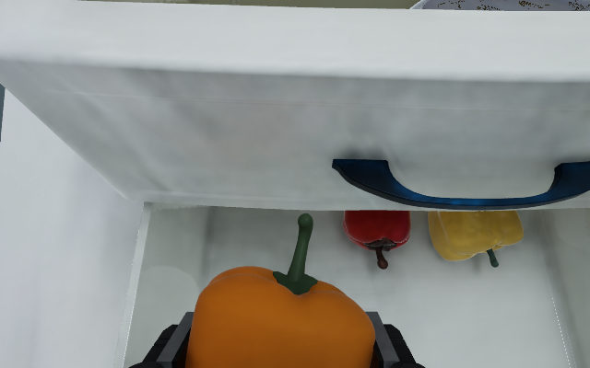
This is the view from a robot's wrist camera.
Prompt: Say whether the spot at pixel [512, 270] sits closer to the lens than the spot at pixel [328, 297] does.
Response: nope

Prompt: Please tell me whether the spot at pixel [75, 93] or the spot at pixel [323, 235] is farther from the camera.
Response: the spot at pixel [323, 235]

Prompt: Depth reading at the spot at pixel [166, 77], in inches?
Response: 5 inches

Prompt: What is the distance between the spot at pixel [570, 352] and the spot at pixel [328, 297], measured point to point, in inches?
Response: 13 inches

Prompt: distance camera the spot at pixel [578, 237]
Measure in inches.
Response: 14 inches

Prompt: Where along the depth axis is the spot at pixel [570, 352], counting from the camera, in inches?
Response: 14 inches

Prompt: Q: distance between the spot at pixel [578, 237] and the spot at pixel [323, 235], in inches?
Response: 9 inches

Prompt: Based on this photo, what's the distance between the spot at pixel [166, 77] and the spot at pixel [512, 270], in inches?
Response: 15 inches

